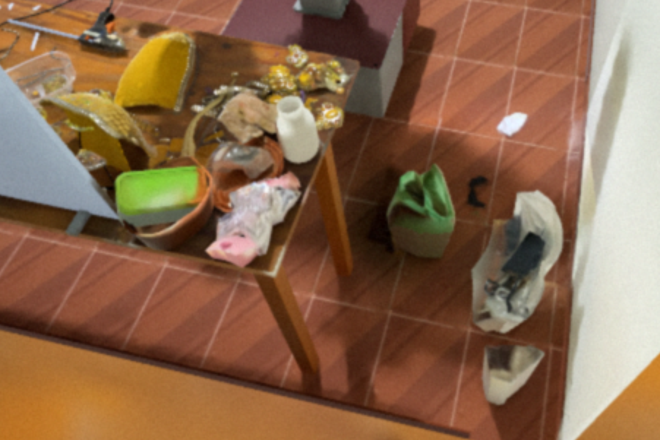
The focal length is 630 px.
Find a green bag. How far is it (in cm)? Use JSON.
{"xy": [428, 202], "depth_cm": 184.4}
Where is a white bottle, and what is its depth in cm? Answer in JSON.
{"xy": [296, 145], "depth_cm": 119.7}
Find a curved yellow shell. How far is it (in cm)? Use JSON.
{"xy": [163, 53], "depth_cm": 133.9}
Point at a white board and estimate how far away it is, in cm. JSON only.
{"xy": [12, 162], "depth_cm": 105.3}
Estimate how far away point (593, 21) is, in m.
2.596
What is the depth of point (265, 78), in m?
1.366
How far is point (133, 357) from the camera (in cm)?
178.3
